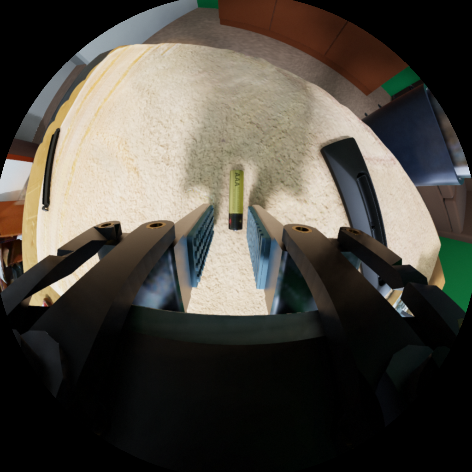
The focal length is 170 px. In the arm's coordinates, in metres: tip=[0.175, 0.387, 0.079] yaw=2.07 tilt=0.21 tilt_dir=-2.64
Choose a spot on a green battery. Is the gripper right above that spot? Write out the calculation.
Green battery: pixel (238, 174)
Where the gripper would land: (230, 221)
Offset right in the picture ≈ 0.003 m
Offset up in the picture ≈ 0.033 m
Picture right, in the arm's axes = (cos(yaw), sin(yaw)) = (cos(2.07), sin(2.07)) = (-0.479, 0.878)
Picture up, in the arm's axes = (-sin(yaw), cos(yaw)) = (-0.878, -0.479)
Move = offset right × picture right + offset up × picture up = 0.003 × (-0.479, 0.878) + 0.033 × (-0.878, -0.479) = (-0.030, -0.013) m
Goal = tip + move = (0.175, 0.387) + (-0.030, -0.013) = (0.145, 0.374) m
Length of the move = √((-0.030)² + (-0.013)²) = 0.033 m
Lined up (within 0.02 m)? 0.033 ≥ 0.02, so no
